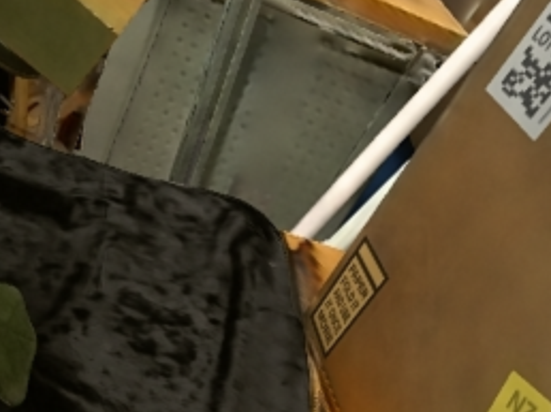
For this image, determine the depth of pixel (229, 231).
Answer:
0.516 m.
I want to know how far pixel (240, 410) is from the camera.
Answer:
0.392 m.
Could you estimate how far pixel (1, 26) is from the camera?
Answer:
0.135 m.
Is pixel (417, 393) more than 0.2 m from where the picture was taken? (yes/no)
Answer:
Yes.
